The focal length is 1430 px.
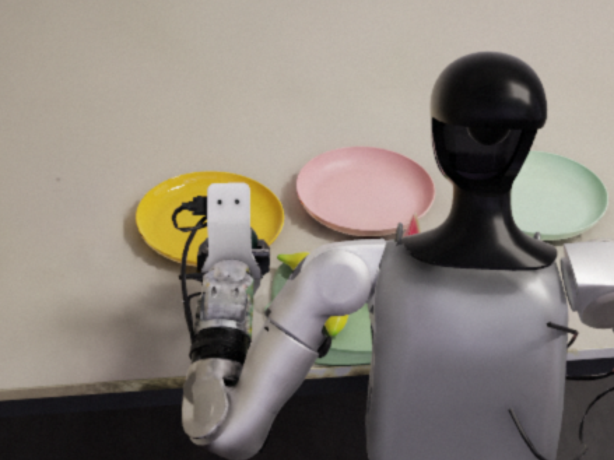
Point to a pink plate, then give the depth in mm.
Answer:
[382,175], 2024 mm

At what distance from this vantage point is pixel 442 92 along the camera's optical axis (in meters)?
1.380

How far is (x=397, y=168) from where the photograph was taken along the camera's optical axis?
79.78 inches

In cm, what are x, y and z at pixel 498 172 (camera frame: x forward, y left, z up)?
(148.2, -19.9, 6.0)

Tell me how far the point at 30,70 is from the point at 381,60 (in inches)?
21.68

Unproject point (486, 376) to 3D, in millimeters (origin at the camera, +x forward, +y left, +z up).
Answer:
(1421, -178, -146)

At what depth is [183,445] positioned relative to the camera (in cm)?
264.2

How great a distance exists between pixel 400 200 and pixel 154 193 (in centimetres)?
34.0

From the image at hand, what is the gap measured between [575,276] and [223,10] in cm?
111.2

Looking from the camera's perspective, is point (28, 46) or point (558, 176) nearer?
point (558, 176)

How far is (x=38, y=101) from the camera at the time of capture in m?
2.146

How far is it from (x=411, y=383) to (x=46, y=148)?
2.743 feet

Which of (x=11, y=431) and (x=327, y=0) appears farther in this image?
(x=11, y=431)

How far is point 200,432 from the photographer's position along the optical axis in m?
1.437

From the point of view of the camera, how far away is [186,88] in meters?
2.188

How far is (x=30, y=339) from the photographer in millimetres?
1743

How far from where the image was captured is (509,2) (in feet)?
7.987

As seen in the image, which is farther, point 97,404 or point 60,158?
point 60,158
